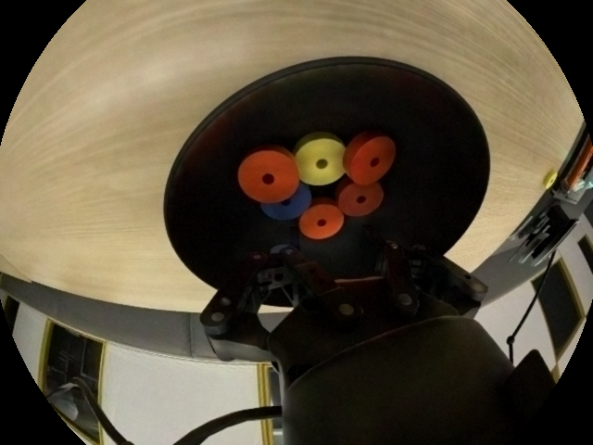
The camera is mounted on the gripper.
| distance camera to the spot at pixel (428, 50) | 79 millimeters |
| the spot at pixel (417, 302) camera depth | 70 millimeters |
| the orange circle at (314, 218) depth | 161 millimeters |
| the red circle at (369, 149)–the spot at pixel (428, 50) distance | 79 millimeters |
